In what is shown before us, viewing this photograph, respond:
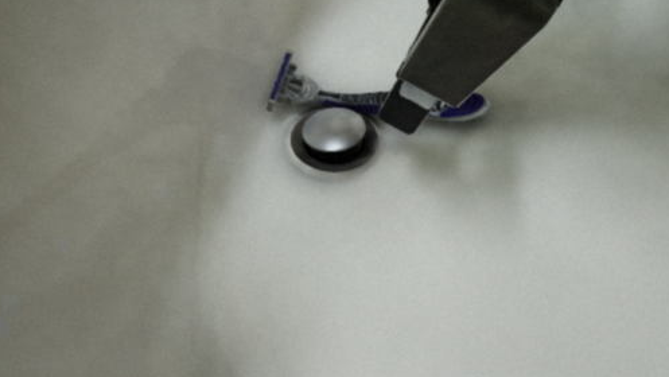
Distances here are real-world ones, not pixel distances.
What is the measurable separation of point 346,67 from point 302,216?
121 mm

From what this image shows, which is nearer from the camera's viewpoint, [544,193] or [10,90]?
[10,90]

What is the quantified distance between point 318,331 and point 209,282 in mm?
45

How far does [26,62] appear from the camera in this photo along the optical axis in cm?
10.0

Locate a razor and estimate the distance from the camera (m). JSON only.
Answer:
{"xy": [357, 103], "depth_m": 0.230}

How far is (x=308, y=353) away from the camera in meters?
0.13

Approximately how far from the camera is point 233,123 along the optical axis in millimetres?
225

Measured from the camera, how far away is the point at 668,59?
7.96 inches

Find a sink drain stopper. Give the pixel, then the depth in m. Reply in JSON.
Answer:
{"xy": [330, 131], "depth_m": 0.215}

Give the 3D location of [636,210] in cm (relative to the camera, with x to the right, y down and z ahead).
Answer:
(12.4, 0.9, 15.9)

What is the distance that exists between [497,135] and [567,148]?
32 millimetres

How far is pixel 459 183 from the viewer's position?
18.9 cm

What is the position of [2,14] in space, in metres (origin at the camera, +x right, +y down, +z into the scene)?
(-0.082, -0.043, 0.095)

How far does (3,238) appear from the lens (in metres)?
0.08

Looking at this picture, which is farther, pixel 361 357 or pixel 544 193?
pixel 544 193

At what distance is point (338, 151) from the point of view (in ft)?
0.69

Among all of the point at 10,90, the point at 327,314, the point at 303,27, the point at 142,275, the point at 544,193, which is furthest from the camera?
the point at 303,27

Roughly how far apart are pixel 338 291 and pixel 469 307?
0.05 metres

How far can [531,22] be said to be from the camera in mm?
104
